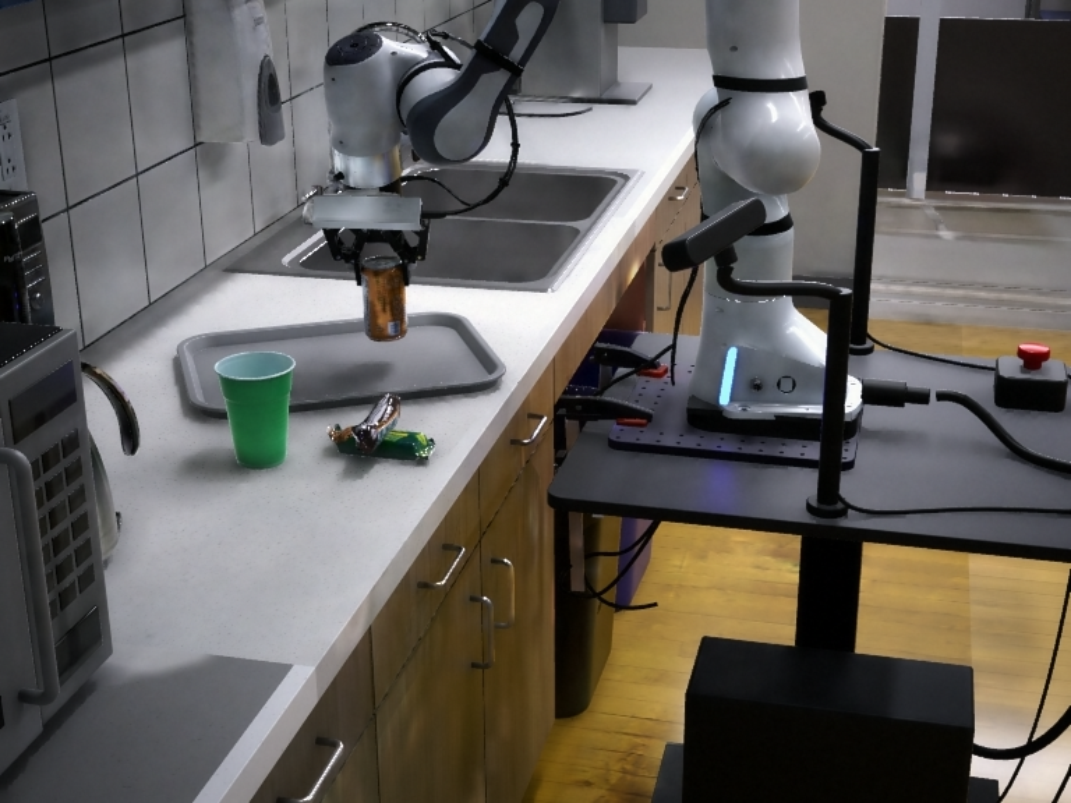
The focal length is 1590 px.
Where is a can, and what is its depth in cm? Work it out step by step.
Position in the image: (392, 297)
Edge pixels: (381, 255), (387, 341)
Size in the image = √((387 − 381)² + (341 − 255)²) = 86 px
True size ≈ 11.7 cm
Distance from the camera = focal length × true size / size in the image = 1590 × 11.7 / 86 = 216.3 cm
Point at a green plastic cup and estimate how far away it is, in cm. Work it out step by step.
Position in the image: (243, 384)
Edge pixels: (254, 351), (254, 469)
Size in the image = 469 − 351 = 118 px
True size ≈ 14.1 cm
Distance from the camera = focal length × true size / size in the image = 1590 × 14.1 / 118 = 190.0 cm
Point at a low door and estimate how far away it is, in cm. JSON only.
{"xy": [410, 731], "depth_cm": 185.5}
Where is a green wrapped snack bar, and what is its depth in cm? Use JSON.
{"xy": [403, 450], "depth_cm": 185.9}
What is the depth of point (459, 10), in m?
3.874
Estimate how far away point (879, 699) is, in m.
2.017
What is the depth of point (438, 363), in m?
2.170
